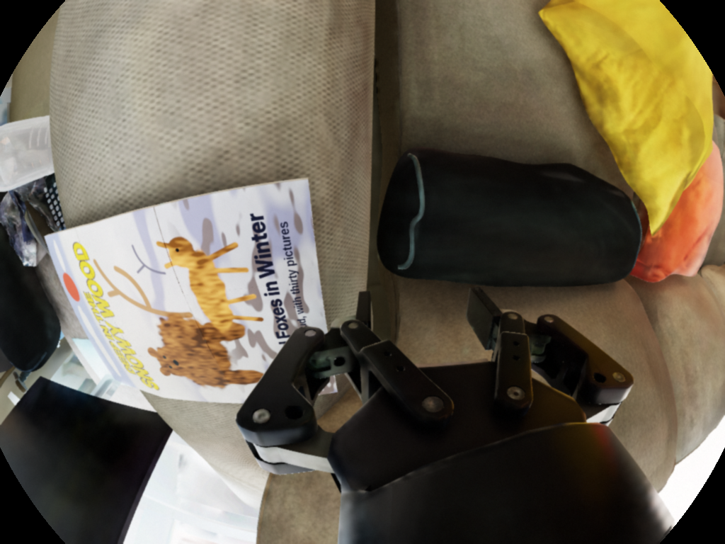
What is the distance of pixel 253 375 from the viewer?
0.549ft

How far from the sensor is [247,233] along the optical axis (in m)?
0.119

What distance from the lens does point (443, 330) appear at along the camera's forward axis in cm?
31.7

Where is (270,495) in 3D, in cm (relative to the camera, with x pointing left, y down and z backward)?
(8.7, 21.2, -19.4)

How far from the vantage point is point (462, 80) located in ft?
0.993

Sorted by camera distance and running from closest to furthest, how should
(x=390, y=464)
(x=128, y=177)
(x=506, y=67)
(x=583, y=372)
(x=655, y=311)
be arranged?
1. (x=390, y=464)
2. (x=583, y=372)
3. (x=128, y=177)
4. (x=506, y=67)
5. (x=655, y=311)

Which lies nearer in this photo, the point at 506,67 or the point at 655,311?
the point at 506,67

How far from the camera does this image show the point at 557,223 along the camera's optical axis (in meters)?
0.252

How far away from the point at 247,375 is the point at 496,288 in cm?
32.2

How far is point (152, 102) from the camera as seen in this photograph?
0.296 feet

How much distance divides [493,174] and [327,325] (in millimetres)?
235

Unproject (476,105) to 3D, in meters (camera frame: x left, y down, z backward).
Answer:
(-0.160, -0.234, -0.320)

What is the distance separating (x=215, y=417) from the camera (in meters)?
0.193

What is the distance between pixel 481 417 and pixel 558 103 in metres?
0.485

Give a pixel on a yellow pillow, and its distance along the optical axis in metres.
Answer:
[637, 135], 0.234 metres

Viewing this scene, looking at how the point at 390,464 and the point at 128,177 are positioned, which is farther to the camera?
the point at 128,177

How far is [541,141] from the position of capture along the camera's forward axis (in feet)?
1.130

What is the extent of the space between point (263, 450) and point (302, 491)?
18.8 centimetres

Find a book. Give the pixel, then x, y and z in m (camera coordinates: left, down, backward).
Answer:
[227, 265], at (0.066, -0.003, -0.125)

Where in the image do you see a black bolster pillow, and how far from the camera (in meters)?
(489, 210), 0.252 meters
